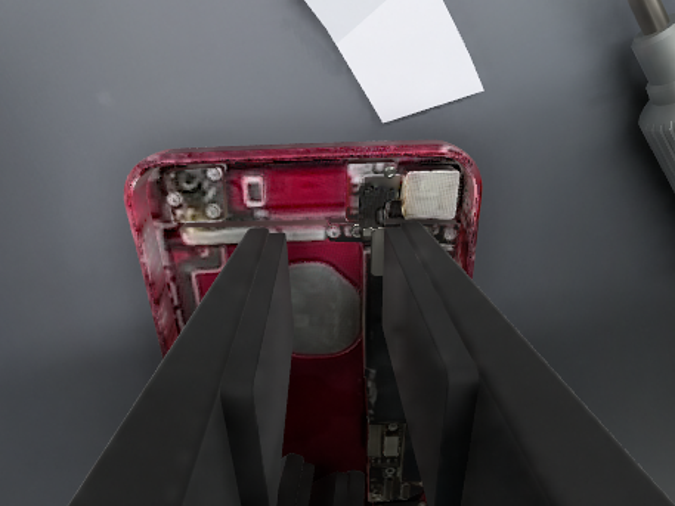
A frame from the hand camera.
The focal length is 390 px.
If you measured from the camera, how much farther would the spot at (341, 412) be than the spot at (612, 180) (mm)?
Around 20 mm.

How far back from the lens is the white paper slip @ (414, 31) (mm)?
Around 65 mm.

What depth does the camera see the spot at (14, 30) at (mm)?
Around 65 mm.

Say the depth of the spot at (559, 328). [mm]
Around 95 mm.

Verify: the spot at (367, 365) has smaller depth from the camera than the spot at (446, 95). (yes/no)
No.

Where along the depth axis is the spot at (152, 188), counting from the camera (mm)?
Around 75 mm.

